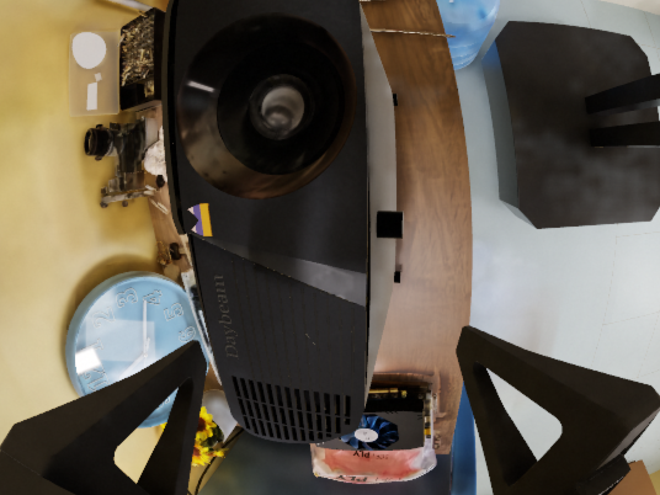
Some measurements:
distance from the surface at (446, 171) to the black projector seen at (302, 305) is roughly 24.7 centimeters
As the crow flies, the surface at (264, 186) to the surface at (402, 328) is 30.4 centimeters.
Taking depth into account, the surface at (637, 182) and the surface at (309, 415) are 108.5 centimeters apart.
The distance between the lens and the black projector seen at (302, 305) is 14.3 centimeters.
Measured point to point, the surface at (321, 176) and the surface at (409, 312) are 29.0 centimeters apart.
